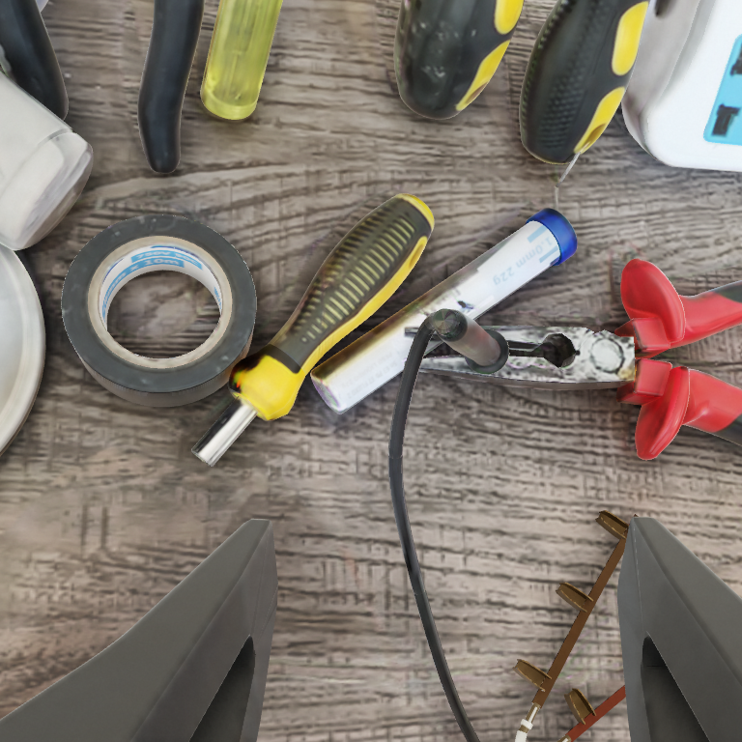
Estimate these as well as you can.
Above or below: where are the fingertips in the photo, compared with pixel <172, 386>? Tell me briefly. The fingertips appear below pixel <172, 386> in the photo.
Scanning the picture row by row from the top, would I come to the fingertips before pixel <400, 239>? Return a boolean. False.
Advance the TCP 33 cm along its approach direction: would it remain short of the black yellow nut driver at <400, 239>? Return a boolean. false
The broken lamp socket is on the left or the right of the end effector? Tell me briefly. I'd say left.
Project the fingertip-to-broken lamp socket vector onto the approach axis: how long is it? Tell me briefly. Something like 12.2 cm.
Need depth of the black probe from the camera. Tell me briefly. Approximately 17.8 cm.
